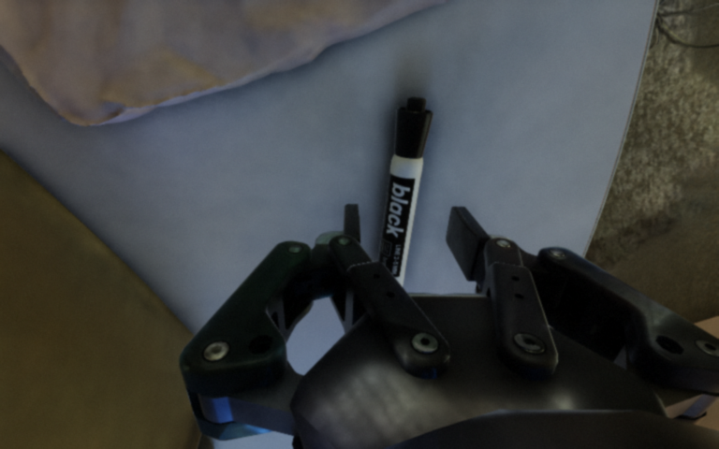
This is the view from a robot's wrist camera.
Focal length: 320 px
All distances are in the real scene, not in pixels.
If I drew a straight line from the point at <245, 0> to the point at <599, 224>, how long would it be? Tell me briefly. roughly 125.3 centimetres
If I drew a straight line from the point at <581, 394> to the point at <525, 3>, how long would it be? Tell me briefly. roughly 17.0 centimetres
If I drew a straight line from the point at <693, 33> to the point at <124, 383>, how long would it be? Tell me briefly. roughly 131.0 centimetres
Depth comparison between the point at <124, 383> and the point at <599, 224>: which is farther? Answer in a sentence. The point at <599, 224> is more distant.
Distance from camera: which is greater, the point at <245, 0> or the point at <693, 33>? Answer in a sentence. The point at <693, 33> is deeper.
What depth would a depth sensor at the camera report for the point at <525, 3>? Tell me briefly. Maybe 15.6 centimetres.
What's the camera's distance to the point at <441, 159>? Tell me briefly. Close to 18.7 centimetres.
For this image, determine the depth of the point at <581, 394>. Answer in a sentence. Its depth is about 7.1 centimetres.
